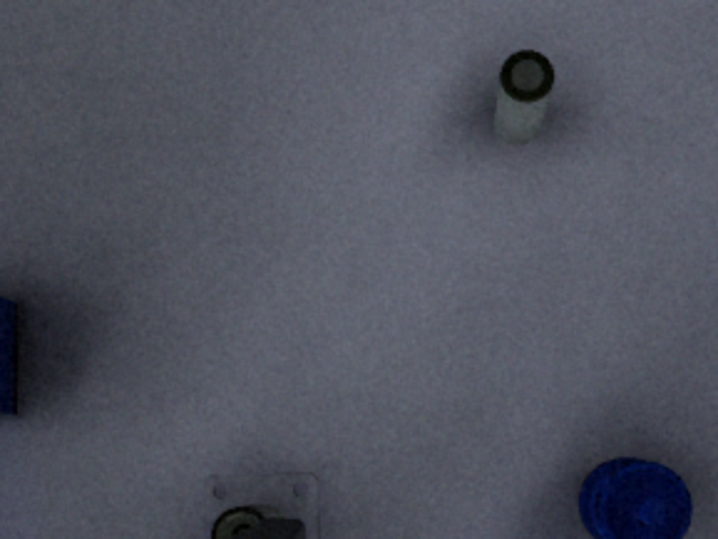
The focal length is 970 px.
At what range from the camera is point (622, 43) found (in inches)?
6.30

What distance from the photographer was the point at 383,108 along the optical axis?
16.1 cm

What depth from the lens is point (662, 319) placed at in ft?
0.49

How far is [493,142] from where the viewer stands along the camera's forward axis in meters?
0.16

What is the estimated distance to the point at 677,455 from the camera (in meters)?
0.15

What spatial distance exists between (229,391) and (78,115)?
5.2 centimetres

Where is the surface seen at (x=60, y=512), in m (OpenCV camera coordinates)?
(-0.047, 0.038, 0.153)

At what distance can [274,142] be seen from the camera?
162 millimetres

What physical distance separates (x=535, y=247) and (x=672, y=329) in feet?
0.08

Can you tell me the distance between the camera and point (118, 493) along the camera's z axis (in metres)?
0.15

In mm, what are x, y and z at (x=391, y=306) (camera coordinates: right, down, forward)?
(5, 6, 155)

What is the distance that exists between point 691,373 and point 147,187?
0.09 meters

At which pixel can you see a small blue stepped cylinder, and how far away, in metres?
(642, 495), 0.132 metres

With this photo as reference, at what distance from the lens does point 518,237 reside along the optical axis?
0.509 ft
